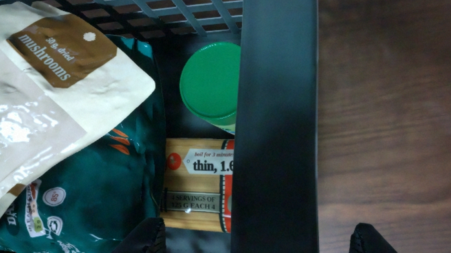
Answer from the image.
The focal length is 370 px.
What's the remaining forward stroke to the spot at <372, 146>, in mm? About 237 mm along the axis.
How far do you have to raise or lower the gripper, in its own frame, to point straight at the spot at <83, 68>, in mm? The gripper should go 17 mm down.
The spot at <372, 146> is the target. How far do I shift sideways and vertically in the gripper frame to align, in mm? The gripper should go 101 mm to the right and 107 mm down.
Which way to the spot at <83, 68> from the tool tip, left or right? From what I can see, left.
